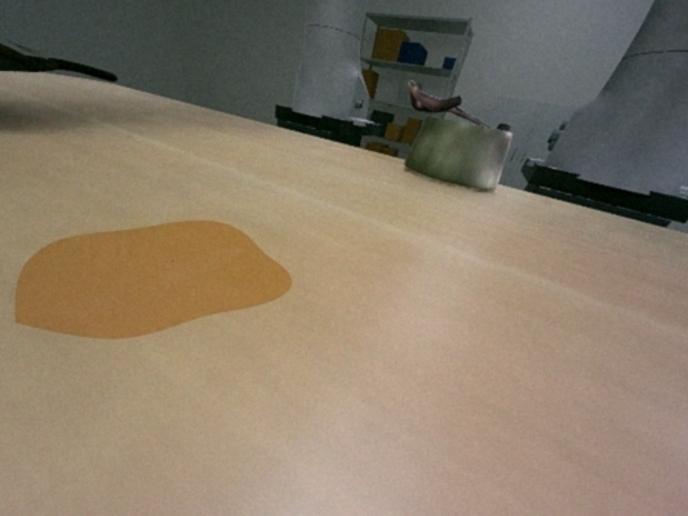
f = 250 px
Query: How much depth separates the spot at pixel <680, 323> from the green cylindrical pot near <479, 155>?
Result: Around 12.8 centimetres
Query: How far away from the viewer does the spot at pixel <402, 310> sit?
Result: Around 6.8 centimetres
Query: The spot at pixel <249, 372> or the spot at pixel <484, 159>: which one is nearer the camera?
Result: The spot at pixel <249, 372>
Query: Depth check: which is nearer the camera, the spot at pixel <644, 121> or the spot at pixel <23, 121>?
Result: The spot at pixel <23, 121>
Query: Give the 3D distance separating the spot at pixel <249, 372> and the green cylindrical pot near <479, 155>.
Result: Around 24.7 centimetres
Query: What's the distance from my viewpoint to the spot at pixel <21, 204>?
Result: Around 7.6 centimetres
